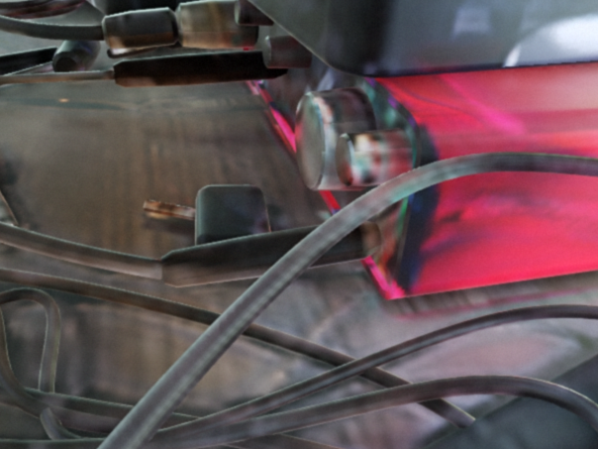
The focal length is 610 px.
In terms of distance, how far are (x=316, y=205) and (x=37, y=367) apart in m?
0.09

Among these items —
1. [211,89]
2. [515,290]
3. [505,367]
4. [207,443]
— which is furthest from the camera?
[211,89]

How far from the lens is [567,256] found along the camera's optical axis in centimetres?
14.3

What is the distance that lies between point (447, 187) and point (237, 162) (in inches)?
3.47

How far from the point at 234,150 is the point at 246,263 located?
0.270ft

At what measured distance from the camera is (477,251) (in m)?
0.13

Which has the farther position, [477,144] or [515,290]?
[515,290]

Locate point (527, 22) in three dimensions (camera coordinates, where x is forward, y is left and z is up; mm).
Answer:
(137, -52, 46)

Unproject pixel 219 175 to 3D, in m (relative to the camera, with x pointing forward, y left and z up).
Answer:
(0.185, 0.024, 0.015)

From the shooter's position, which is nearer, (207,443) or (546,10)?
(207,443)

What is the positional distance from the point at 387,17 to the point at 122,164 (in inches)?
3.91

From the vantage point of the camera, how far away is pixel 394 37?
4.96 inches

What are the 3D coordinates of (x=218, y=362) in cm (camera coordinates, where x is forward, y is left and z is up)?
(12.2, 1.6, -2.7)

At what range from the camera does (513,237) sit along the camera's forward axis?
13.5cm

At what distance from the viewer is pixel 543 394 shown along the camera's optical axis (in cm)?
9.5

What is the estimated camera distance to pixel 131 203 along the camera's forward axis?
16.9 cm

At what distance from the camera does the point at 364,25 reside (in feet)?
0.41

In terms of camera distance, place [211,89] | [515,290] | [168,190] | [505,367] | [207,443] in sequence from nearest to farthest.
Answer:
1. [207,443]
2. [505,367]
3. [515,290]
4. [168,190]
5. [211,89]

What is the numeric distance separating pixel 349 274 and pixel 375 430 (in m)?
0.05

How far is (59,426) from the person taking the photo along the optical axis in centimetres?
10.1

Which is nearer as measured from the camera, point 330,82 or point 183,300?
point 183,300

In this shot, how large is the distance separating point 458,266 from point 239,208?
0.175ft

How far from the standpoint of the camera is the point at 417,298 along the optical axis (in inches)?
5.62
